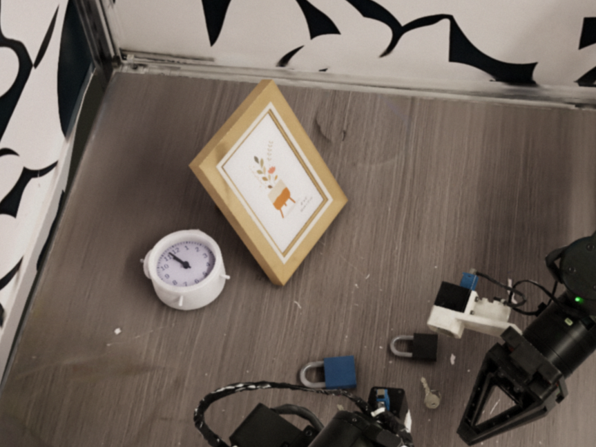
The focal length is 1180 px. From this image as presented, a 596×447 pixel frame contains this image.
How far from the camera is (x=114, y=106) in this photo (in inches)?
61.82

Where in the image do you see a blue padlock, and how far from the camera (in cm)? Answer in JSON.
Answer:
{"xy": [340, 378], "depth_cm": 129.7}

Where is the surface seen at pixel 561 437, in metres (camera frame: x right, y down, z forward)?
(0.283, 0.229, 1.253)

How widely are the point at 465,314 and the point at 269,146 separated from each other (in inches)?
14.31

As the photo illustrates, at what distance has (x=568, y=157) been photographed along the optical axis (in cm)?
146.3

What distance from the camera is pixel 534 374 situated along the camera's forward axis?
3.423 ft

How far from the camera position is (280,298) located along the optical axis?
137.8 cm

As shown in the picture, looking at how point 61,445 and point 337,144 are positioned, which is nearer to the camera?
point 61,445

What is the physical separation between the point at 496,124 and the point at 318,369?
413mm

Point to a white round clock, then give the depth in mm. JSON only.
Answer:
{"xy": [177, 269], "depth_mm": 1375}

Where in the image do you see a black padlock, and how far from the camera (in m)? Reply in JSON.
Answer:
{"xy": [423, 343], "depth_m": 1.315}

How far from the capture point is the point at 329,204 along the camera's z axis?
142.1cm

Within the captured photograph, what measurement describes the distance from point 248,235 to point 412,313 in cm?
21.0

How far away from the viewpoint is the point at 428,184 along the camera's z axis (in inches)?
57.32

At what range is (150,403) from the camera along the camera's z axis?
131.2 centimetres

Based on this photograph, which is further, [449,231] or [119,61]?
[119,61]

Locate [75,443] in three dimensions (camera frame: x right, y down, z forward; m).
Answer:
(-0.244, 0.241, 1.291)

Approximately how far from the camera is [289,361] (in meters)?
1.33

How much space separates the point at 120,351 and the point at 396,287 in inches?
12.89

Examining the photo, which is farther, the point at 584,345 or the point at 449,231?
the point at 449,231
